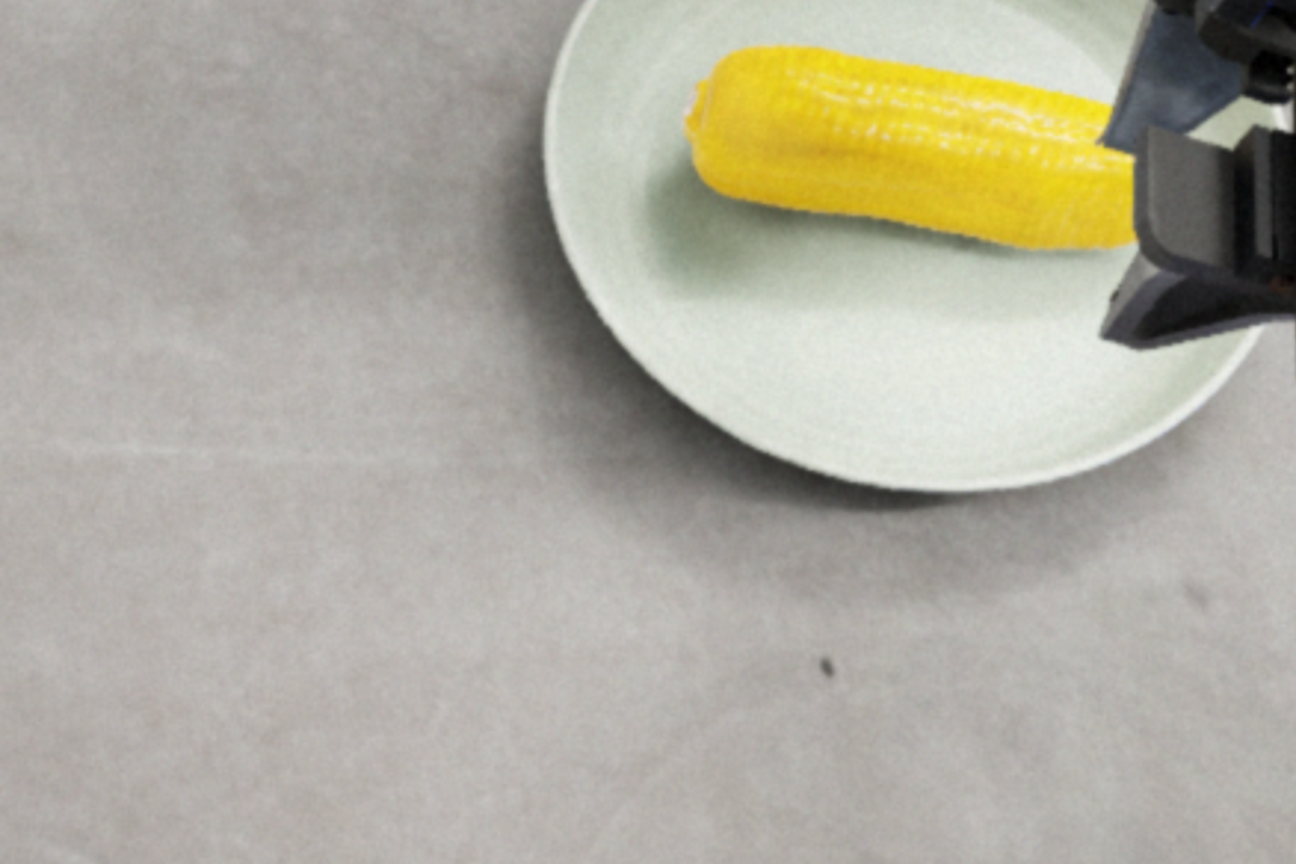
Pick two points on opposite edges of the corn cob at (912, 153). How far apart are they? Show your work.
Actual size ~ 4.0 cm
Endpoints: (901, 221), (928, 68)
Size in pixels = sqrt((928 - 901)**2 + (221 - 68)**2) = 155 px
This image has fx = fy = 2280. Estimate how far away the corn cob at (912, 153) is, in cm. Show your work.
Distance from the camera = focal length * actual size / size in pixels = 2280 * 4.0 / 155 = 58.8 cm
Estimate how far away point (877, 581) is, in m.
0.564
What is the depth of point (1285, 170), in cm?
40.4
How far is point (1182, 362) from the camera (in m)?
0.586
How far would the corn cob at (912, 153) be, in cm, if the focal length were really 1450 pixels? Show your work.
Distance from the camera = focal length * actual size / size in pixels = 1450 * 4.0 / 155 = 37.4 cm
